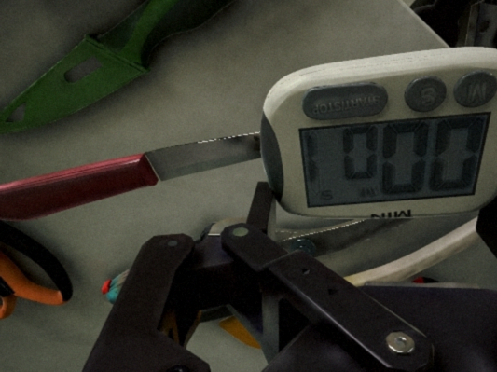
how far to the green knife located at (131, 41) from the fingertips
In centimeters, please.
approx 13.5 cm
